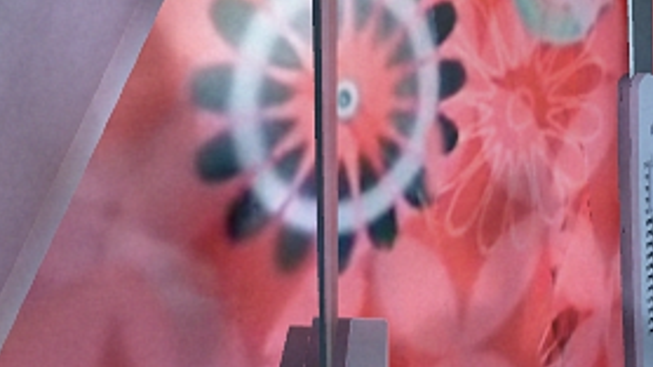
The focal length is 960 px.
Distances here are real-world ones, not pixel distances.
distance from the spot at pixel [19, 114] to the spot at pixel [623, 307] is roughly 291 mm
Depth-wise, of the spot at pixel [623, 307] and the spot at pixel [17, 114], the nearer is the spot at pixel [17, 114].
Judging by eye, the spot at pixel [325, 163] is 64 mm from the camera.
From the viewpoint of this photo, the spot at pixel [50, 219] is 165 mm away.
